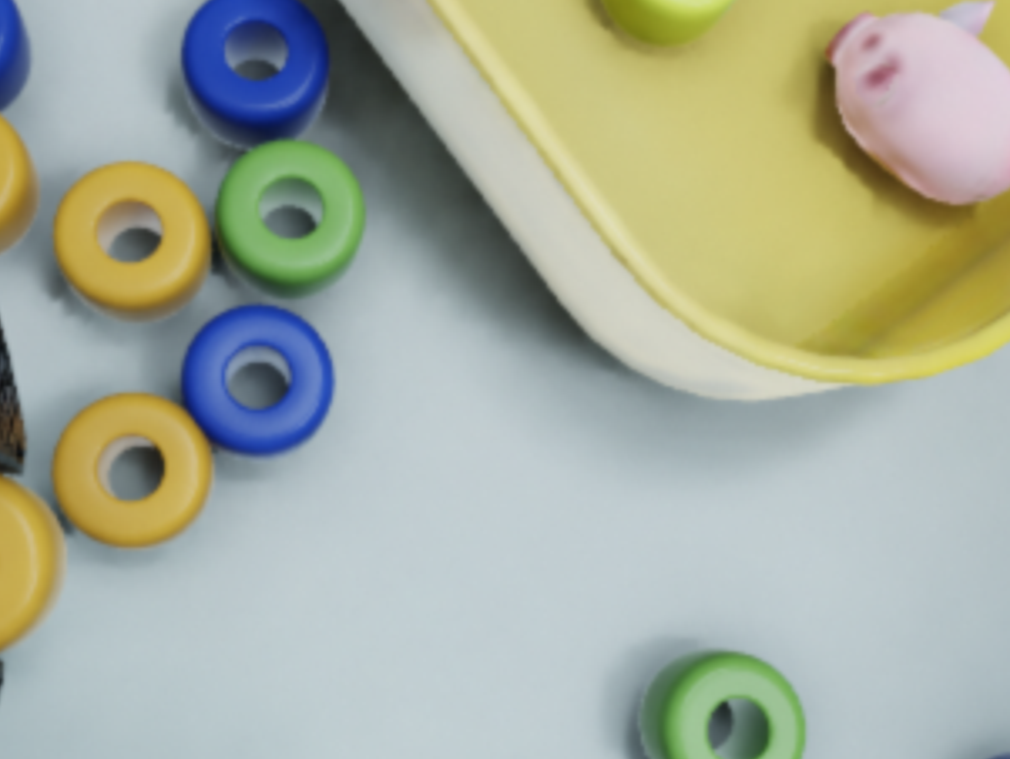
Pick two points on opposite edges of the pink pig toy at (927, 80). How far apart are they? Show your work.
Actual span ~ 3.9 cm
Endpoints: (911, 13), (959, 204)
Span in the image = sqrt((959 - 911)**2 + (204 - 13)**2) = 197 px
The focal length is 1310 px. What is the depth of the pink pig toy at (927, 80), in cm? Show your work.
Depth = focal length * actual span / span in the image = 1310 * 3.9 / 197 = 25.9 cm
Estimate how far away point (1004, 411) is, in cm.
27.3
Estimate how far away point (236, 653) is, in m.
0.244
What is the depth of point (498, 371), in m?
0.259
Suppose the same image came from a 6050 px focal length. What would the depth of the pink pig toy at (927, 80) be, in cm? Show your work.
Depth = focal length * actual span / span in the image = 6050 * 3.9 / 197 = 119.8 cm
